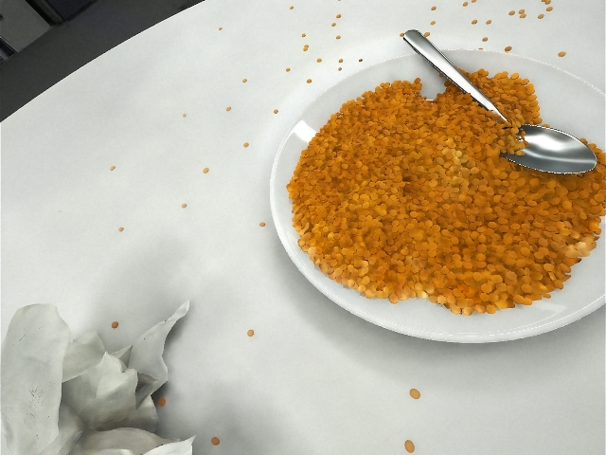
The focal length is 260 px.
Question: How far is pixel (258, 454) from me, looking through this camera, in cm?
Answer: 12.0

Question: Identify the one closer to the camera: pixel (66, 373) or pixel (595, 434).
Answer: pixel (595, 434)

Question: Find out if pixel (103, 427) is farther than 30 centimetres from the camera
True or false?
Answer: False.

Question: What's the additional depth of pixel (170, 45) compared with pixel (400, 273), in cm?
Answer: 18.8

